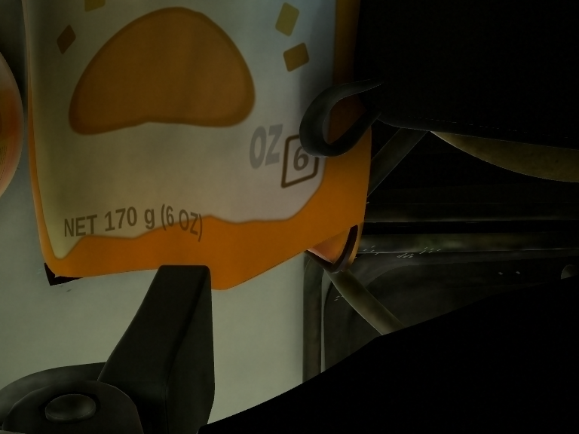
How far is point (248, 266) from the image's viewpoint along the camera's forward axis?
22.3 centimetres

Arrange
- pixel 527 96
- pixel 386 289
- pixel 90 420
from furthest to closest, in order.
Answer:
pixel 386 289, pixel 527 96, pixel 90 420

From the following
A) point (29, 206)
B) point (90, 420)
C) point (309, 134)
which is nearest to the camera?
point (90, 420)

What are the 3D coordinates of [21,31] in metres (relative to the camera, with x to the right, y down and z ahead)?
(-0.088, -0.061, 0.280)

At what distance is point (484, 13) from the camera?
229 mm

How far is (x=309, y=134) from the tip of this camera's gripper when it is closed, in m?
0.099

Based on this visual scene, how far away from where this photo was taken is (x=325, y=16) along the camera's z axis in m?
0.223

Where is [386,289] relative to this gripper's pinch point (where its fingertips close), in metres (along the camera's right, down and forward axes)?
(0.023, 0.012, 0.198)

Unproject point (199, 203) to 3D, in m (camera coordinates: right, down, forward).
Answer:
(-0.023, -0.004, 0.218)

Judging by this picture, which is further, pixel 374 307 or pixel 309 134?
pixel 374 307

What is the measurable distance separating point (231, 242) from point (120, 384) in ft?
0.449

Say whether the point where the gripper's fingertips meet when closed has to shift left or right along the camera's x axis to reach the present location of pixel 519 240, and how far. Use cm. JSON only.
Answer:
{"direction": "right", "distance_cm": 6.8}

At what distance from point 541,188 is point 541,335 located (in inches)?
12.00

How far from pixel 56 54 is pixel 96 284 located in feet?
0.286

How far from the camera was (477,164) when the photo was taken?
0.314 m

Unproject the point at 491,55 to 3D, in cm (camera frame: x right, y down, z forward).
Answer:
(5.6, -4.4, 23.1)

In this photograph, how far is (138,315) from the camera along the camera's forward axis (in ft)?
0.330

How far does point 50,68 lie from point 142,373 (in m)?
0.182

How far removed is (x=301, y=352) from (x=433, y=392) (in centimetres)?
29.4

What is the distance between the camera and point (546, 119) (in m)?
0.238

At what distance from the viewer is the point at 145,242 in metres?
0.220

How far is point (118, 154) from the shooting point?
23.1 cm

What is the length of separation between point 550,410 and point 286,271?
11.17 inches

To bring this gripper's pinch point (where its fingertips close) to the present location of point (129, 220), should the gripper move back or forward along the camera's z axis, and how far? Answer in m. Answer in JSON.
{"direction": "forward", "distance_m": 0.101}

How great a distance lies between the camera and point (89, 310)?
301mm

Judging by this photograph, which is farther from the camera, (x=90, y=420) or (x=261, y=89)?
(x=261, y=89)

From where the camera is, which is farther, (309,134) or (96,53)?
(96,53)
